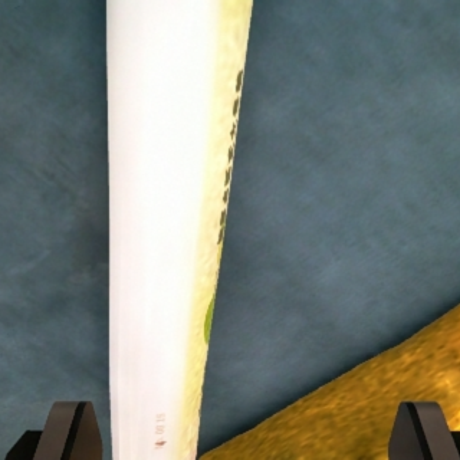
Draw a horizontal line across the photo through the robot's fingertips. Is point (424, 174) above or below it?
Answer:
In the photo, point (424, 174) is above the robot's fingertips.
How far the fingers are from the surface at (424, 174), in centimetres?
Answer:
Distance is 13.0 cm.
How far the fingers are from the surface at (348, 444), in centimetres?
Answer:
Distance is 13.6 cm.
